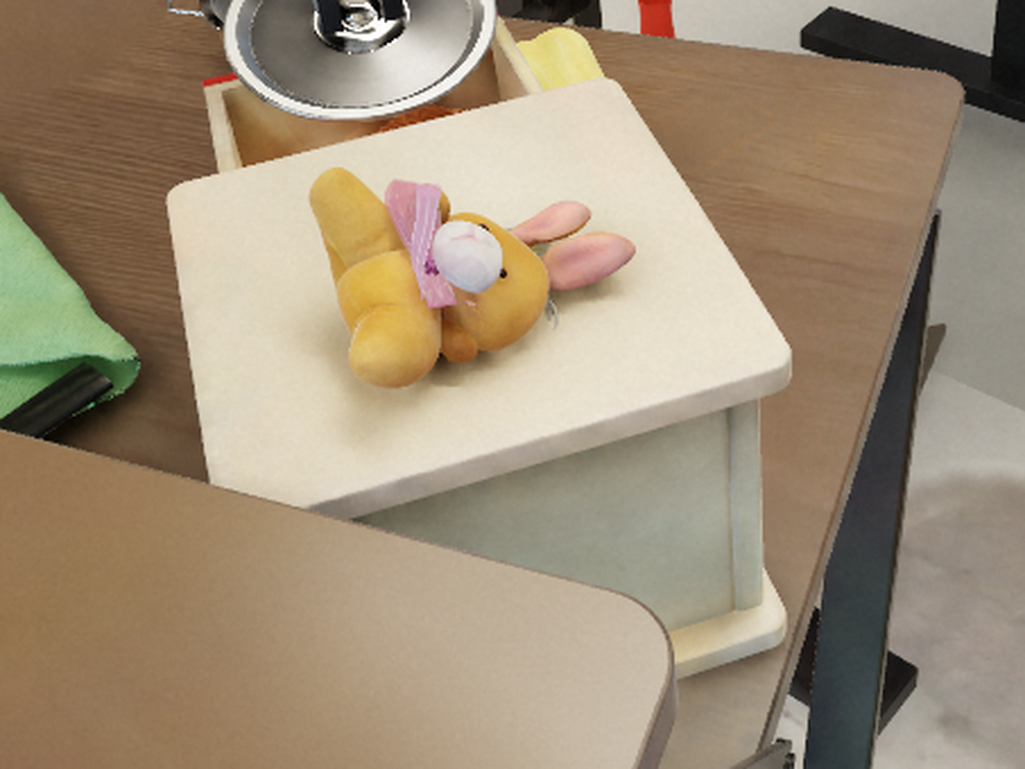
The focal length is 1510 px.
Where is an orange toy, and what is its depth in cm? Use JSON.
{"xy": [392, 317], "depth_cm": 37.3}
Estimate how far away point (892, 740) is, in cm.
120.7
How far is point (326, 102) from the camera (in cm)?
52.5
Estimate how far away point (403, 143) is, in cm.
47.9
